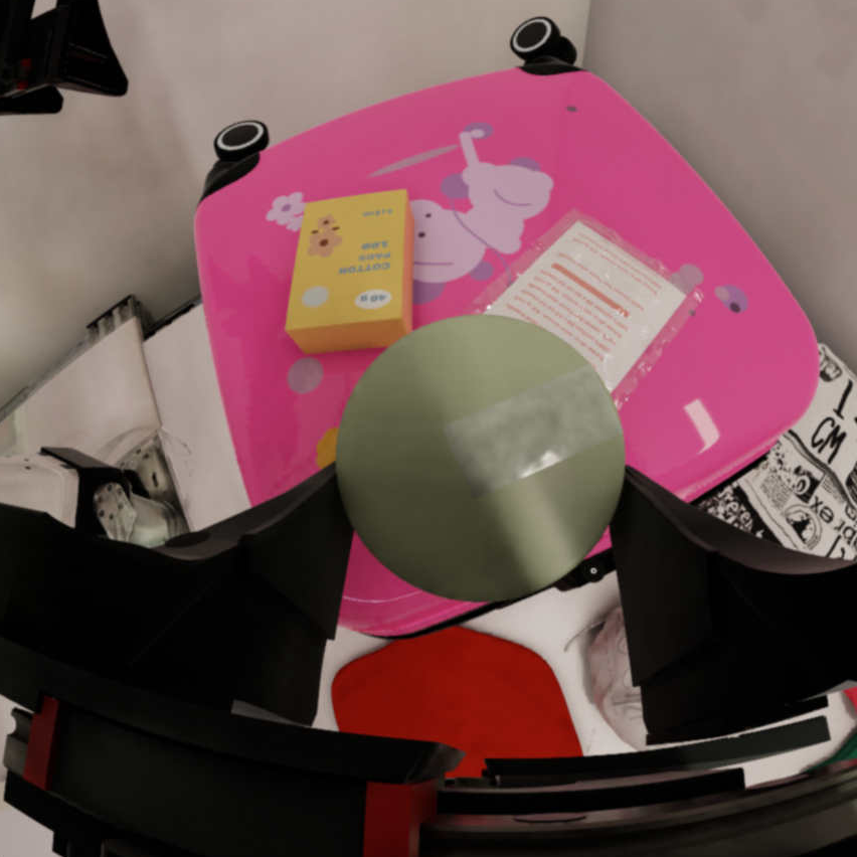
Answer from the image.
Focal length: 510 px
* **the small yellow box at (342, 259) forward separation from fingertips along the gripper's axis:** 0.15 metres.
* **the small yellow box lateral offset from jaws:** Left 0.08 metres.
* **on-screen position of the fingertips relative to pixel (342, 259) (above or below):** Below.
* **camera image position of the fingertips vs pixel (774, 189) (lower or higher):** Lower.
